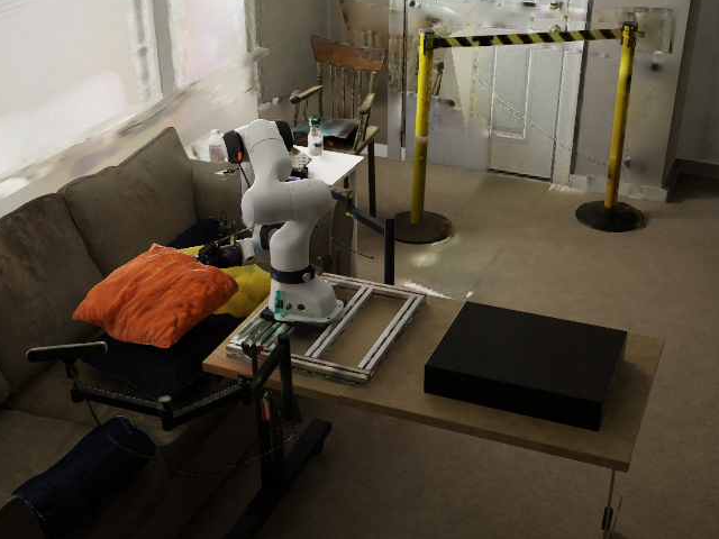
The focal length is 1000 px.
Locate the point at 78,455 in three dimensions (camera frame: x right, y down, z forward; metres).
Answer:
(-0.738, 0.487, 2.610)

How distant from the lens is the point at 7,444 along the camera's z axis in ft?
9.461

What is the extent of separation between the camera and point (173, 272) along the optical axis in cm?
307.8

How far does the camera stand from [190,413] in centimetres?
228.0

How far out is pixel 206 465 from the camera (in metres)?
3.262

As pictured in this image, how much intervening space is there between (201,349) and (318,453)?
71.9cm

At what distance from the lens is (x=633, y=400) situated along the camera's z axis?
2.596m

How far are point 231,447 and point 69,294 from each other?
75.2 cm

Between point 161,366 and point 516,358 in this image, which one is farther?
point 161,366

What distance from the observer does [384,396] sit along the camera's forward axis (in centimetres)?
262.4

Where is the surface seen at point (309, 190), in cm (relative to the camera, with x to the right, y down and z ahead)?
(-13.8, -21.9, 276.9)

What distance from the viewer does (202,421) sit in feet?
10.101

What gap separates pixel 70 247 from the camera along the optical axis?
3.386 metres

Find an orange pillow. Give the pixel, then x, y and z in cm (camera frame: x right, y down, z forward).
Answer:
(164, 279), at (-59.3, 2.9, 304.4)

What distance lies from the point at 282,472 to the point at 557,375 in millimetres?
1147

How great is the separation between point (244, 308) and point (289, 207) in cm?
81.6

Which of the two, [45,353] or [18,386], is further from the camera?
[18,386]

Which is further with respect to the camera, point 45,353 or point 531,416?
point 531,416
